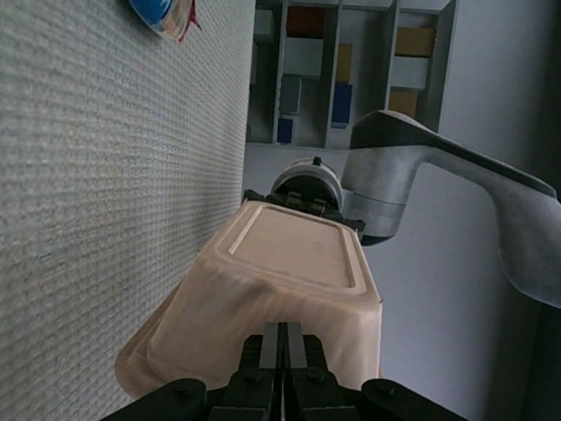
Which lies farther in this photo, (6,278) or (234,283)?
(6,278)

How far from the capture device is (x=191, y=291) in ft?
0.556

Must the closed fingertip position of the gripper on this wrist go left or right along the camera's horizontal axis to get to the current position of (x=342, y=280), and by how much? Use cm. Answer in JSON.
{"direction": "right", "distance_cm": 2.8}

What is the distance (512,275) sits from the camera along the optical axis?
1.663 feet

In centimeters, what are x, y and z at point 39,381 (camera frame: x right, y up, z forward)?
(-13.3, -9.4, 22.9)

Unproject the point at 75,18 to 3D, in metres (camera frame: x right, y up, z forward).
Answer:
(-0.114, 0.107, 0.231)

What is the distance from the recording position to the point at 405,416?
100mm

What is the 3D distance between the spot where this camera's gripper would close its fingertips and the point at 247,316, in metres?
0.021

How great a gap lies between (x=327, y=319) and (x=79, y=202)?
0.566 ft

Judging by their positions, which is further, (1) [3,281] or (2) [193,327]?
(1) [3,281]

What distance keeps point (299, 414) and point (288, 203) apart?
11.22 inches

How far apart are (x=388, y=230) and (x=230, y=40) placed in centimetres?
35.3

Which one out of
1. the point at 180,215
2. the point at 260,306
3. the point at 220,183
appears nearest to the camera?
the point at 260,306

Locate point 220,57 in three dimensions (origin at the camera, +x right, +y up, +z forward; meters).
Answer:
(-0.081, 0.205, 0.556)

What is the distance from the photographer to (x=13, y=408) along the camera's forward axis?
21.0cm

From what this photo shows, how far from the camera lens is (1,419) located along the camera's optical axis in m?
0.201

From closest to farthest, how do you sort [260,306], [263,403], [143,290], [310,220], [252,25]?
1. [263,403]
2. [260,306]
3. [310,220]
4. [143,290]
5. [252,25]

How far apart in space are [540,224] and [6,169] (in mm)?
512

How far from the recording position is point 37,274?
0.718 ft

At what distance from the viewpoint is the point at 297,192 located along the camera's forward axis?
17.47 inches

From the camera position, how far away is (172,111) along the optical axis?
1.301 feet

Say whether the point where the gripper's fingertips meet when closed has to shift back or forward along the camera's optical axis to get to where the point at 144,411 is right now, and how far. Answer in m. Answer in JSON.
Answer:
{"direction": "back", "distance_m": 0.053}

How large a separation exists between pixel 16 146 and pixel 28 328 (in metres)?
0.094

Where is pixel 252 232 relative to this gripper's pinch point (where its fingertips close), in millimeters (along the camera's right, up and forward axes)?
(-16, 41, 75)

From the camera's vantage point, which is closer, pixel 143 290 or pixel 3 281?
pixel 3 281

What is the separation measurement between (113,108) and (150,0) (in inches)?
2.90

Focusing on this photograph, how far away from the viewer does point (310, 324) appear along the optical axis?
16.5 centimetres
